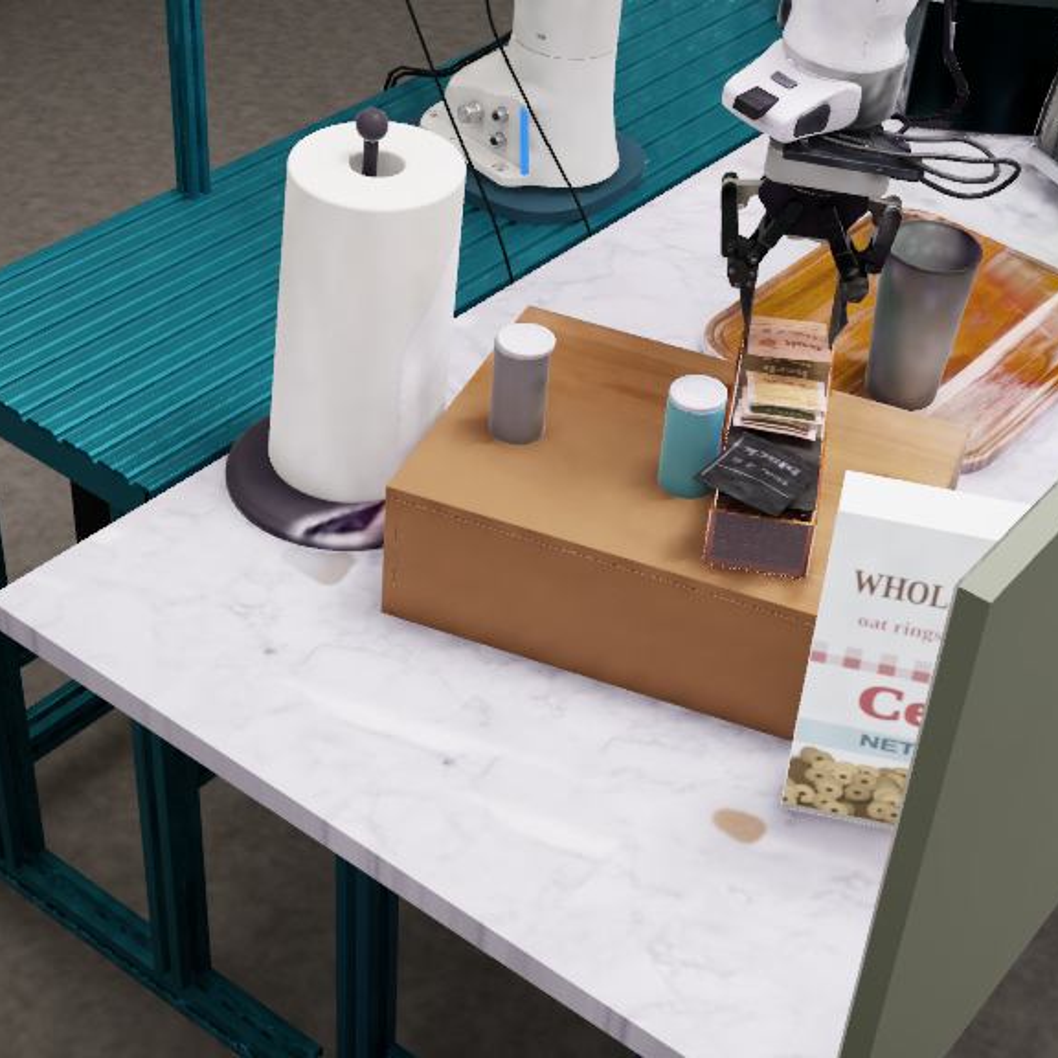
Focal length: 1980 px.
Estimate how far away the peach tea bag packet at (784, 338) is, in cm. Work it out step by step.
Real size ≈ 6.3 cm
Edges: (749, 335), (828, 343)
Size in the image = √((828 − 749)² + (343 − 335)²) = 79 px
Depth = focal length × real size ÷ size in the image = 1980 × 6.3 ÷ 79 = 157.9 cm
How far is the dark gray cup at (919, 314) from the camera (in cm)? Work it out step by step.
Real size ≈ 7.8 cm
Edges: (876, 300), (958, 328)
Size in the image = √((958 − 876)² + (328 − 300)²) = 87 px
Depth = focal length × real size ÷ size in the image = 1980 × 7.8 ÷ 87 = 177.5 cm
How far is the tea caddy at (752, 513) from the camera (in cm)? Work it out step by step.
Real size ≈ 7.7 cm
Edges: (711, 508), (817, 523)
Size in the image = √((817 − 711)² + (523 − 508)²) = 107 px
Depth = focal length × real size ÷ size in the image = 1980 × 7.7 ÷ 107 = 142.5 cm
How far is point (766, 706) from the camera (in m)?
1.50
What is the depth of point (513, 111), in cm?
207.2
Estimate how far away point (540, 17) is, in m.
2.01
